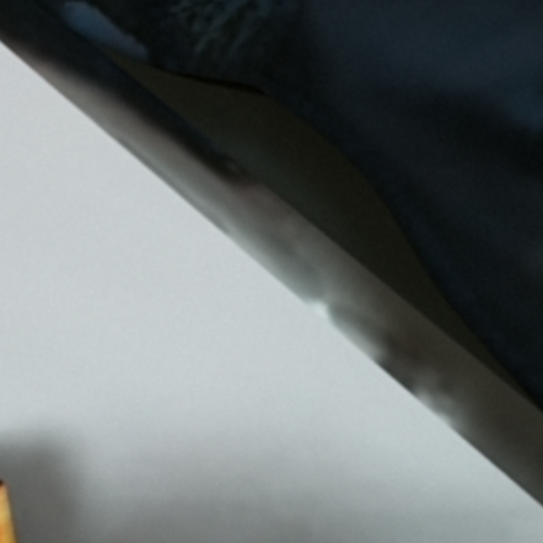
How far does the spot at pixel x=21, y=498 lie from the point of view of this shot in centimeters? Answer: 20 centimetres
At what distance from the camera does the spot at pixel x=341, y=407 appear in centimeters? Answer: 23 centimetres
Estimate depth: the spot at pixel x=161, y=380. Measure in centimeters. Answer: 23 centimetres
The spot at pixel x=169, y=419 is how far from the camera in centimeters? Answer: 22 centimetres
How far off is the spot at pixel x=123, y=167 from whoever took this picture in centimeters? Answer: 25 centimetres
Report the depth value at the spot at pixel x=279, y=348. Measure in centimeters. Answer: 24 centimetres
